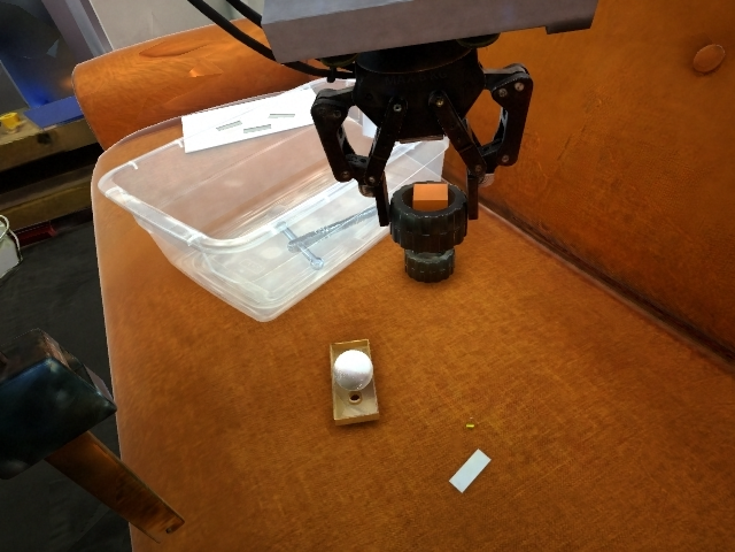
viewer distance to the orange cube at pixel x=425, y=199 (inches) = 13
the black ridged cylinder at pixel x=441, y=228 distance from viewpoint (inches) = 13
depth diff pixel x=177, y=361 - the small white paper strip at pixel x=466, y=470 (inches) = 5
